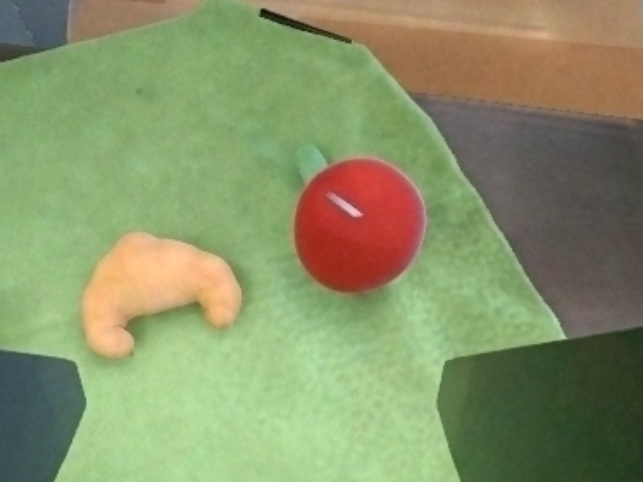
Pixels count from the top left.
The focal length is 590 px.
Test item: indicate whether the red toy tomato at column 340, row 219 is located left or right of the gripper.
Right.

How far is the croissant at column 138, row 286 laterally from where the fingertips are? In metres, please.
0.051 m to the left.

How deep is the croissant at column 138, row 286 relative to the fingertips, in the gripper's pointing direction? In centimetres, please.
About 10.0 cm.

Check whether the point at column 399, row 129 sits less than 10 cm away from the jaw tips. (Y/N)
N.

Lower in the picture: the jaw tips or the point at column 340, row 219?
The jaw tips.

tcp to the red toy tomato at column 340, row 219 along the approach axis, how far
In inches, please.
About 3.9 in.

